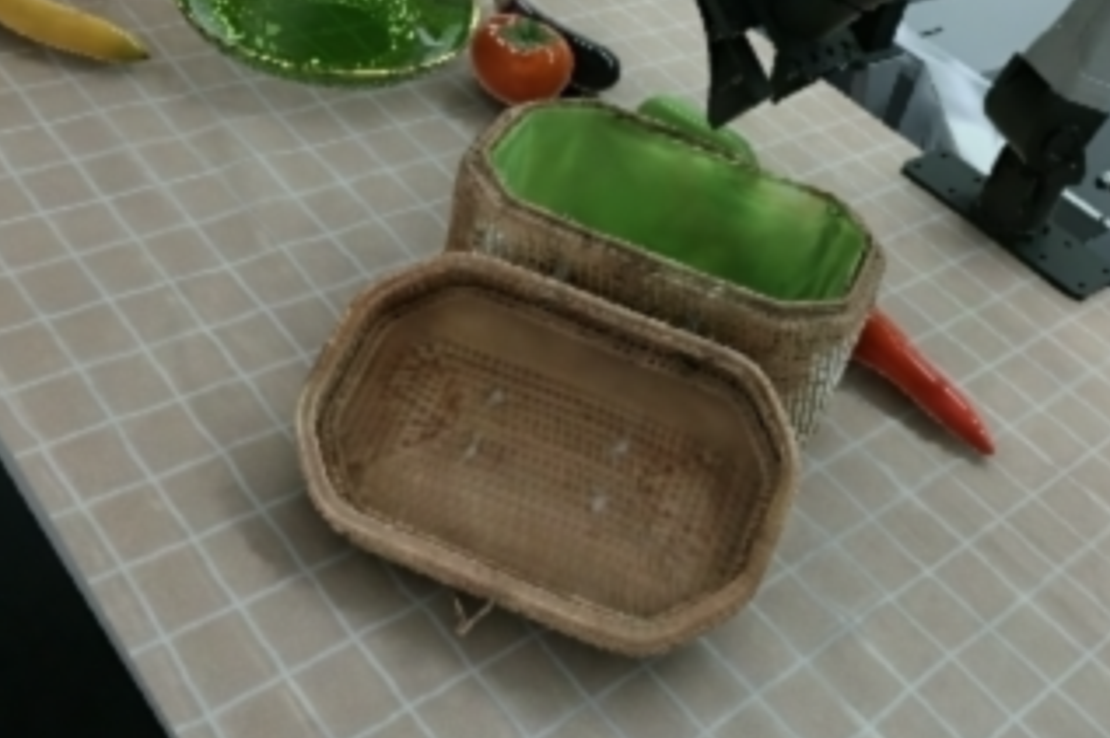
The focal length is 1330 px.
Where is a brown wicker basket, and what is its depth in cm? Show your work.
Position in the image: (565, 288)
Endpoints: (355, 297), (801, 475)
Size in pixels = √((801 − 355)² + (475 − 297)²) = 480 px
True size ≈ 27.0 cm
Distance from the camera = focal length × true size / size in pixels = 1330 × 27.0 / 480 = 74.8 cm
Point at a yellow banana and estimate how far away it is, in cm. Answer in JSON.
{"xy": [85, 40], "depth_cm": 99.1}
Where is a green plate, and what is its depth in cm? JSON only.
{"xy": [313, 29], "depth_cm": 111.4}
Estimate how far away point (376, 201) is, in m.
0.957
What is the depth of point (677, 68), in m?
1.227
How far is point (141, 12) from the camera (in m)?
1.080
